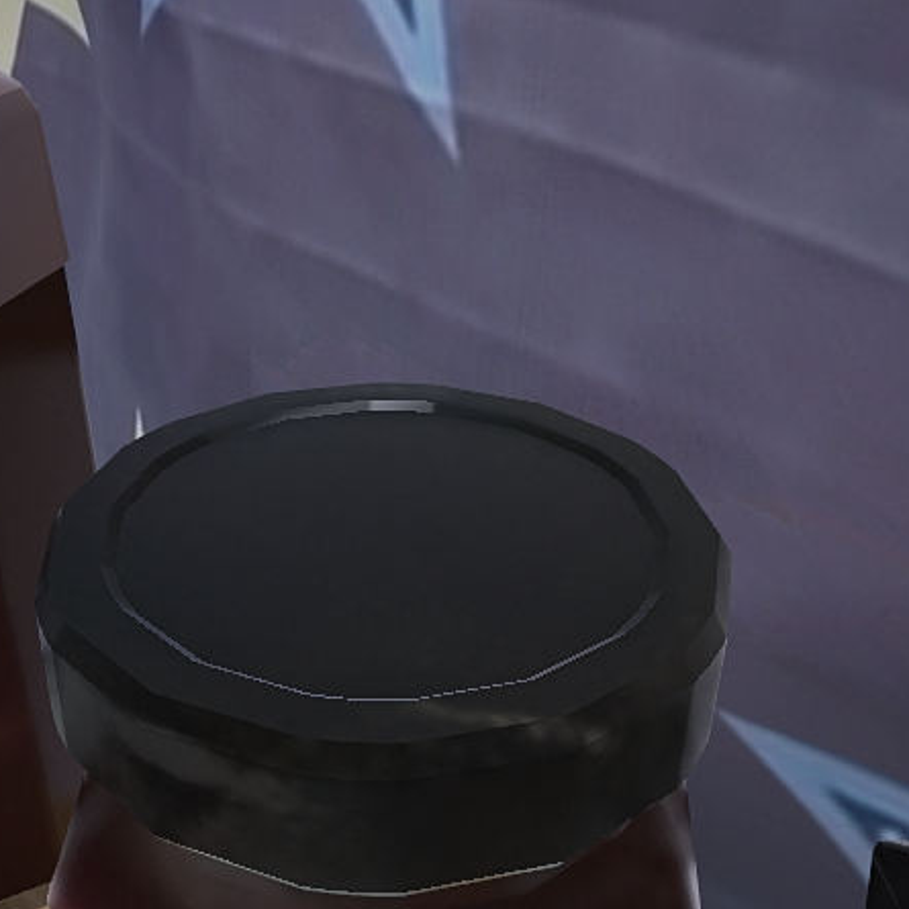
how far do the fingers have to go forward to get to the surface at (387, 158)
=> 15.2 cm
Find the gripper displacement, left-right and up-down in the camera view, that aligns it with the surface at (387, 158).
=> 0.1 cm to the left / 8.1 cm up
